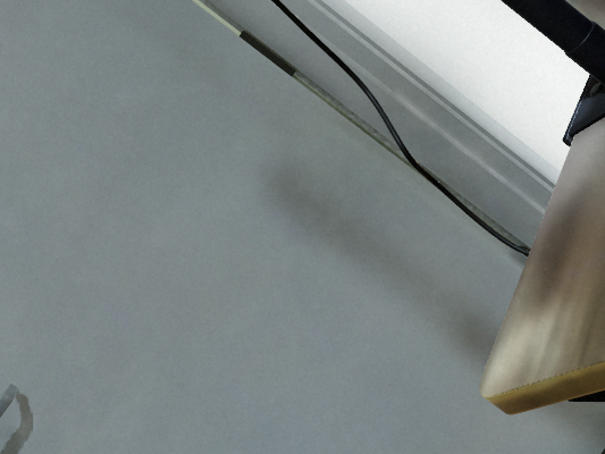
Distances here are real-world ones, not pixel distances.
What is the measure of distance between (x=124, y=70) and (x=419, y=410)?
2.487 ft

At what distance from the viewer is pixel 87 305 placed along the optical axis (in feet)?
4.86

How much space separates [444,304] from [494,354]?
1.05 metres

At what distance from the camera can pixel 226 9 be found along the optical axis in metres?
1.51

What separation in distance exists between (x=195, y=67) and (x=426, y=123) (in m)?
0.39

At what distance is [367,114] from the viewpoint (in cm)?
155.8

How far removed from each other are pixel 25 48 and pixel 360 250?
2.079 feet

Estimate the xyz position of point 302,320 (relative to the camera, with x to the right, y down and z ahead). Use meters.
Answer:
(0.000, 0.158, 1.547)

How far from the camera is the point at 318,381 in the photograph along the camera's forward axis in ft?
5.10

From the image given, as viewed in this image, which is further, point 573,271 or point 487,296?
point 487,296

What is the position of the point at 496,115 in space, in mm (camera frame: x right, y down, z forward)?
(325, -187, 1538)

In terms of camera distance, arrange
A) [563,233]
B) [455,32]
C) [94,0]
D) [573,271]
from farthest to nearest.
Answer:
1. [455,32]
2. [94,0]
3. [563,233]
4. [573,271]

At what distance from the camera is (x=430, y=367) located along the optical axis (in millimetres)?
1592

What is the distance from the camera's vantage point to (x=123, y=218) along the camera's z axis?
1486 millimetres

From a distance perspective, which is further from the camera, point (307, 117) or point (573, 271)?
point (307, 117)

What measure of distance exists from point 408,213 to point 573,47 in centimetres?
95.1

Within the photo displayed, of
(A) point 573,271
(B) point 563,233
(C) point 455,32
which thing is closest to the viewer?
(A) point 573,271

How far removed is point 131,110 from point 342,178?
0.37 meters

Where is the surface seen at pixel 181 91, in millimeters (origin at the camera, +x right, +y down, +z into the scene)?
(-198, -221, 1496)

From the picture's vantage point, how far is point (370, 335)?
5.151ft

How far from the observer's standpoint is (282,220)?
1.53m

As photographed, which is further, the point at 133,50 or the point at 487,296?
the point at 487,296

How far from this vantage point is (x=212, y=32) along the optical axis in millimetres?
1503
